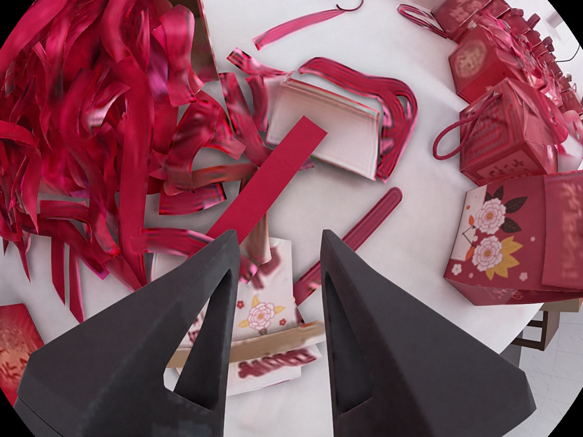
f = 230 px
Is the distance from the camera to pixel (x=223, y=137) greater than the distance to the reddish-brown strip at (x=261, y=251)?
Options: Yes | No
Yes
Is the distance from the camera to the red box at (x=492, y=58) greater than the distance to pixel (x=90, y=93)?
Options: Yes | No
Yes
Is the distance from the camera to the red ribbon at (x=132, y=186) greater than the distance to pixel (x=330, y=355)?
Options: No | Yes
Yes
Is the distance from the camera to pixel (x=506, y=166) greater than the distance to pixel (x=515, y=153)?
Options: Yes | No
Yes
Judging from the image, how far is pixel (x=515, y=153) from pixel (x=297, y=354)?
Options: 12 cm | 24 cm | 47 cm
24 cm
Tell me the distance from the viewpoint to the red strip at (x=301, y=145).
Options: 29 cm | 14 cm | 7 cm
14 cm
